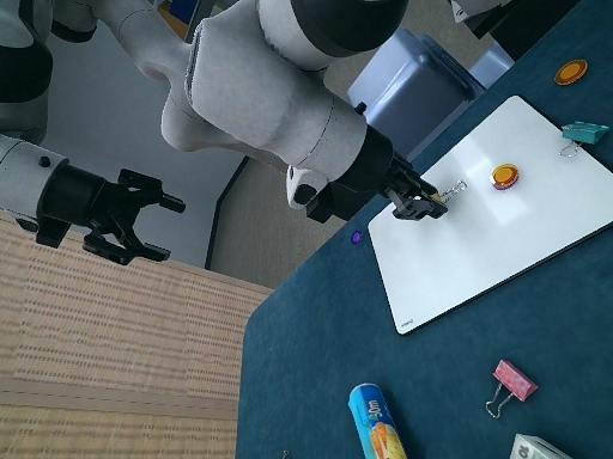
Operator: Report the depth value at the pink binder clip at (x=507, y=375).
Robot: Roughly 30.8 centimetres.
Operator: How much further away from here is the orange disc at (x=504, y=172) than the teal binder clip at (x=580, y=128)?
Robot: Roughly 5.9 centimetres.
Operator: Is it the point at (x=80, y=177) or the point at (x=310, y=140) that's farther from the camera?
Robot: The point at (x=80, y=177).
Operator: From the camera, how far is the point at (x=231, y=29)?
Robot: Roughly 26.8 centimetres.
